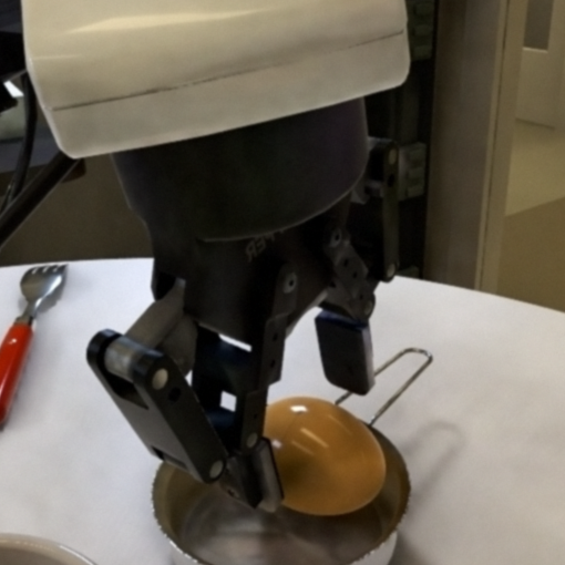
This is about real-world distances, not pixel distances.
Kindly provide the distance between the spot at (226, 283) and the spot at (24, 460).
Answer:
~7.3 inches
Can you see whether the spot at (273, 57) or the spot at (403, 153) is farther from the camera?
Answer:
The spot at (403, 153)
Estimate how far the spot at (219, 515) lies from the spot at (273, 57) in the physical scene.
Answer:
~9.1 inches
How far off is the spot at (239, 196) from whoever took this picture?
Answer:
~7.6 inches
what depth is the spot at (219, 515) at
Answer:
~12.2 inches
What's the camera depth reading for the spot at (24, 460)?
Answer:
~13.7 inches
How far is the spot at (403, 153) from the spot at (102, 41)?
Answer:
~56.7 inches
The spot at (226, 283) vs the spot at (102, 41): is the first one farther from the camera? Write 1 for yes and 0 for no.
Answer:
1
